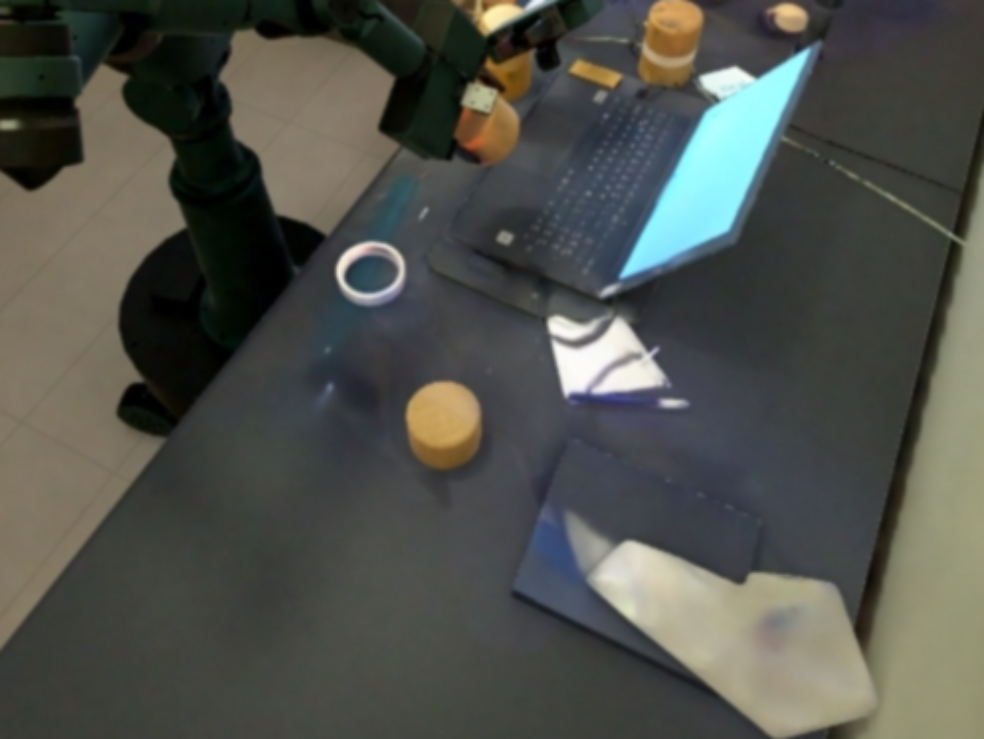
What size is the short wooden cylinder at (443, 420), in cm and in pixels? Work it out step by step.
Actual size ≈ 10.2 cm
Edges: (443, 382), (443, 469)
Size in pixels = 469 - 382 = 87 px
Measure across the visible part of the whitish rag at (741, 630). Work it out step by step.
Actual size ≈ 14.7 cm
Edges: (701, 679), (787, 574)
Size in pixels = √((787 - 701)² + (679 - 574)²) = 136 px
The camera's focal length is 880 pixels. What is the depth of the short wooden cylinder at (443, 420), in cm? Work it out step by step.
Distance = focal length · actual size / size in pixels = 880 · 10.2 / 87 = 103.2 cm
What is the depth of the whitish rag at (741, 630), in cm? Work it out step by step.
Distance = focal length · actual size / size in pixels = 880 · 14.7 / 136 = 95.1 cm
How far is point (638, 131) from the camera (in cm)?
133.7
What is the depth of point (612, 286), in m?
1.140
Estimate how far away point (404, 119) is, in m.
0.907
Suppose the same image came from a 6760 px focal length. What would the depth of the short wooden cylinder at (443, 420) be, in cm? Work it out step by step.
Distance = focal length · actual size / size in pixels = 6760 · 10.2 / 87 = 792.6 cm
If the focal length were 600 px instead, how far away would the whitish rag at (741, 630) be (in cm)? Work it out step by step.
Distance = focal length · actual size / size in pixels = 600 · 14.7 / 136 = 64.9 cm
